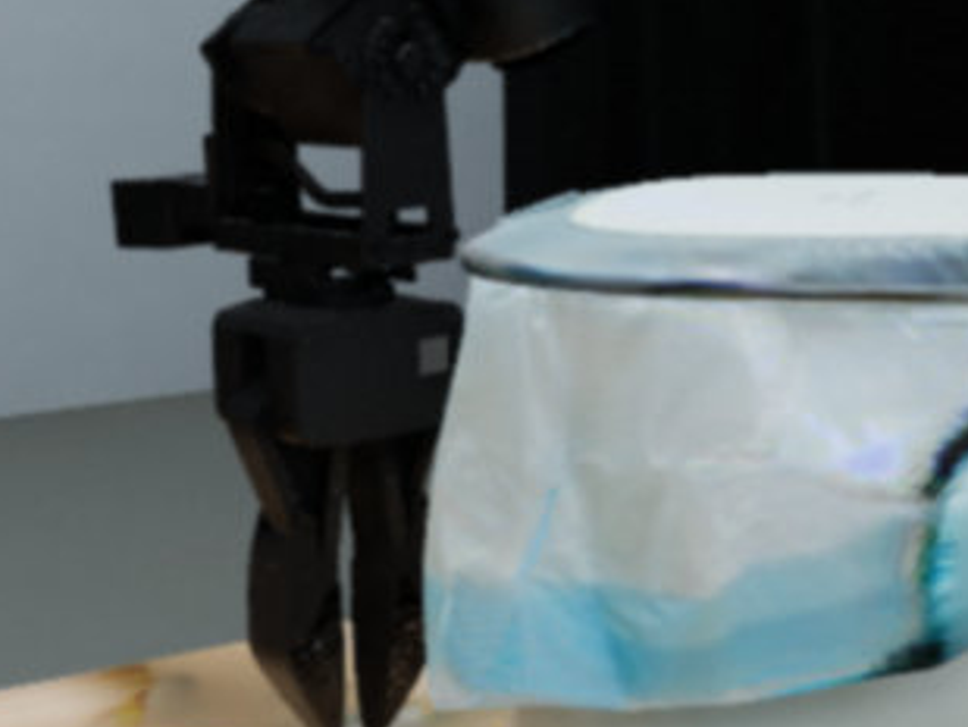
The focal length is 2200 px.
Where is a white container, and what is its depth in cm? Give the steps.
Position in the image: (812, 490)
Endpoints: (830, 300), (830, 686)
Apparent size = 686 - 300 = 386 px
True size ≈ 9.8 cm
Depth = focal length · true size / apparent size = 2200 · 9.8 / 386 = 55.9 cm
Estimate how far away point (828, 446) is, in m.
0.549
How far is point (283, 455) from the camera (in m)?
0.812
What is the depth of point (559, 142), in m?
2.170
